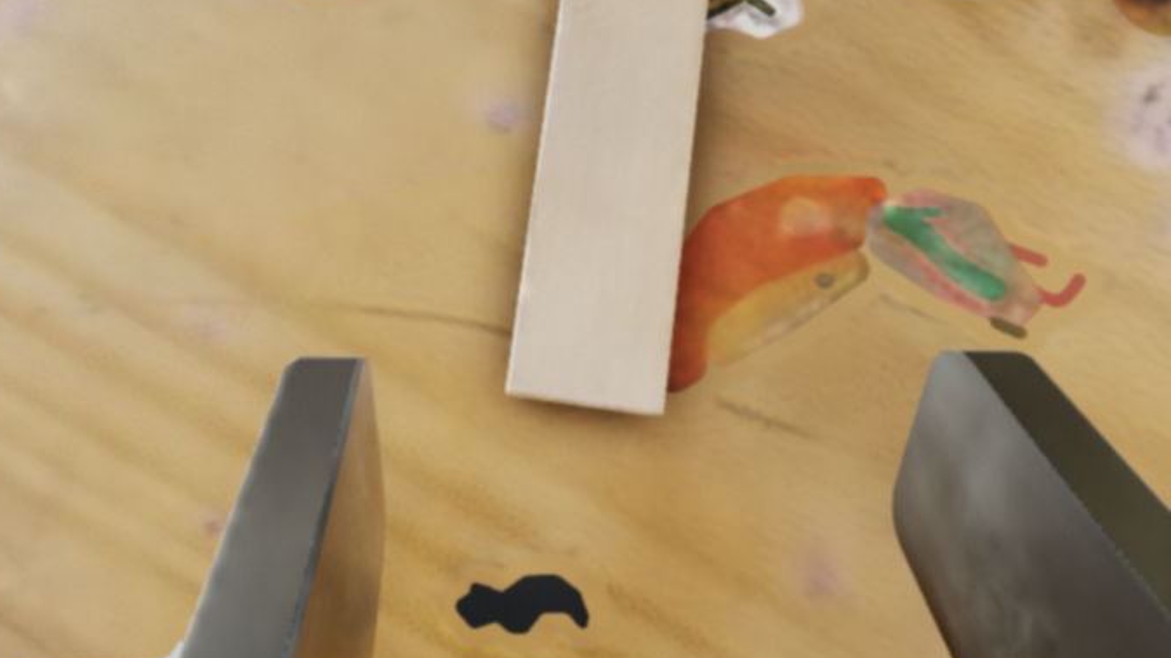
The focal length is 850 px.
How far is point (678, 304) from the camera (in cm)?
14.7
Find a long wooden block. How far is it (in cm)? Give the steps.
Pixel: (633, 82)
Edges: (537, 171), (687, 191)
Span in the image = √((687 - 537)² + (191 - 171)²) = 151 px
Physical span ≈ 2.4 cm
Distance = focal length · physical span / span in the image = 850 · 2.4 / 151 = 13.5 cm
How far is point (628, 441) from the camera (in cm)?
14.3
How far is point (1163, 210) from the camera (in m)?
0.15
